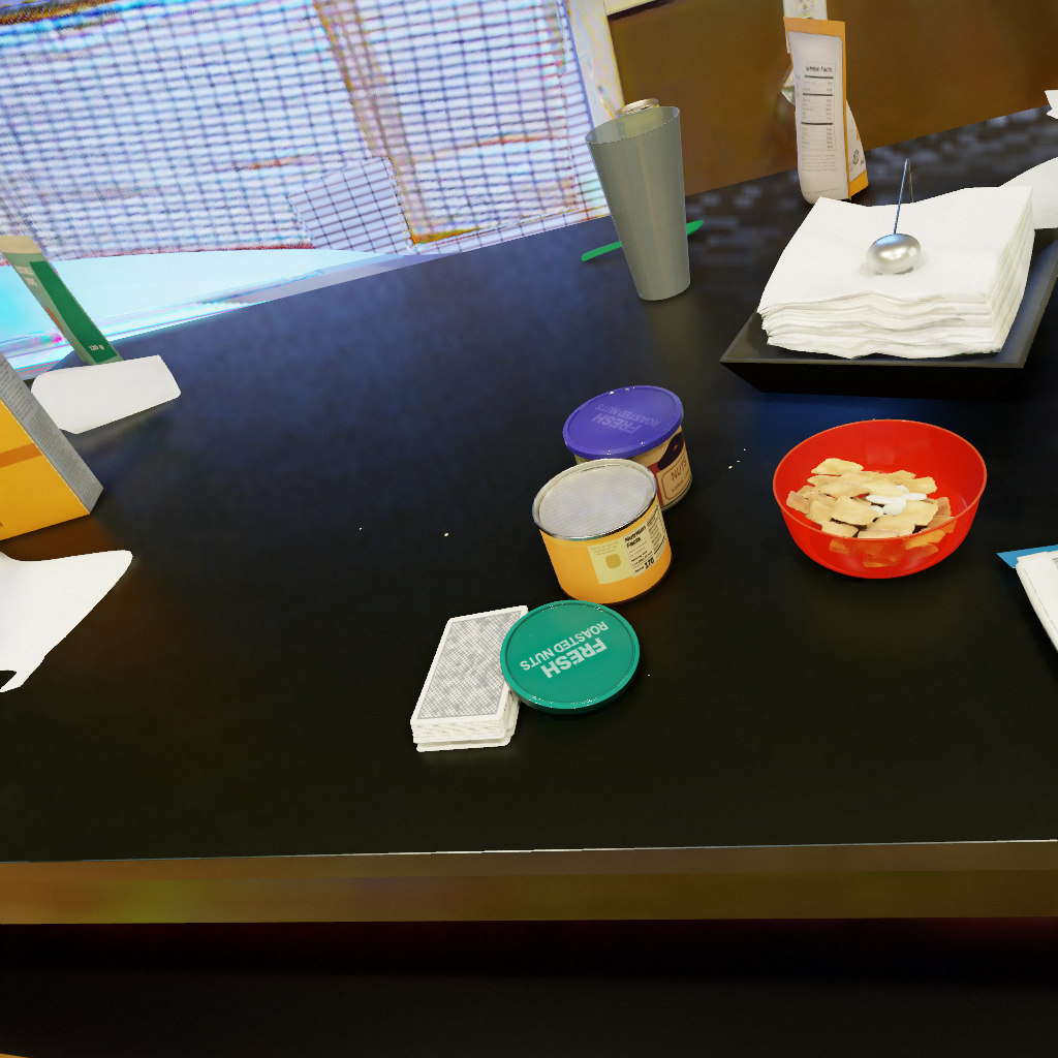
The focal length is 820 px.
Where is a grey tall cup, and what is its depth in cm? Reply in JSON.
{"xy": [639, 142], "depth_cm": 77.1}
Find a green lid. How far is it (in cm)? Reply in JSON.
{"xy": [576, 659], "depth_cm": 50.0}
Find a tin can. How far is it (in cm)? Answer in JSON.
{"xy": [614, 525], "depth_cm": 51.5}
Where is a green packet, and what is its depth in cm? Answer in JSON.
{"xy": [70, 310], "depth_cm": 121.8}
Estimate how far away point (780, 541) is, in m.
0.546
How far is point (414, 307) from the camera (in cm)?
109.2
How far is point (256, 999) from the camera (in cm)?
71.4
